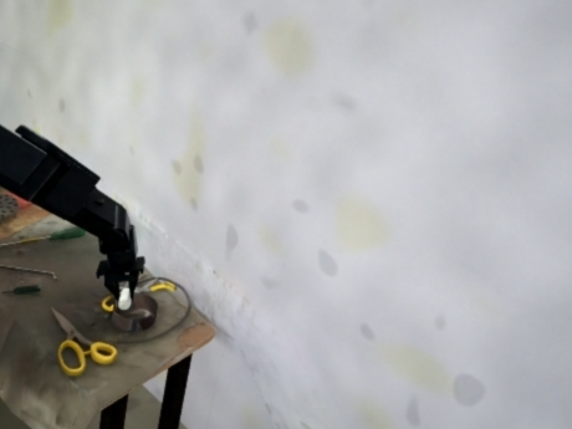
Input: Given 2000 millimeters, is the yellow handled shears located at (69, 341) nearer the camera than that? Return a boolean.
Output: true
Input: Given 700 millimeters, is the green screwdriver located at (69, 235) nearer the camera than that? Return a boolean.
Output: false
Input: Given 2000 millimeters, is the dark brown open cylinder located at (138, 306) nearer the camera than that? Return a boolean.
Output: true
